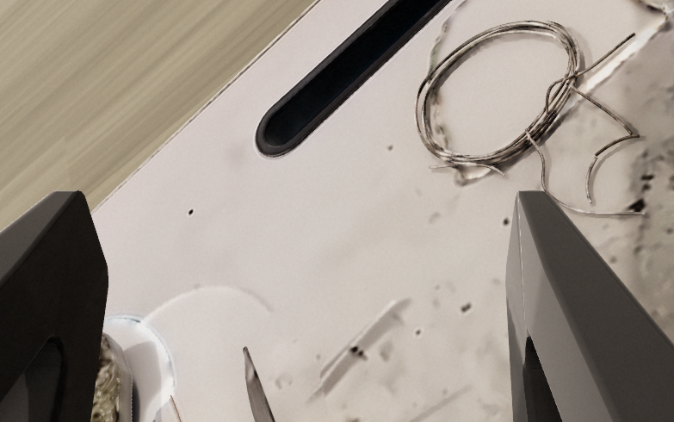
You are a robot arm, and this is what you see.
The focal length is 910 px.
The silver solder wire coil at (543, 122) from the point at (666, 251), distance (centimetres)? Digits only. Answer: 5.0
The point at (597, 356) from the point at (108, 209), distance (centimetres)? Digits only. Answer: 29.8
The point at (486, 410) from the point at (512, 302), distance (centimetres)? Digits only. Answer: 11.9
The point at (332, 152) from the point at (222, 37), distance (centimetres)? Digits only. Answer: 58.2
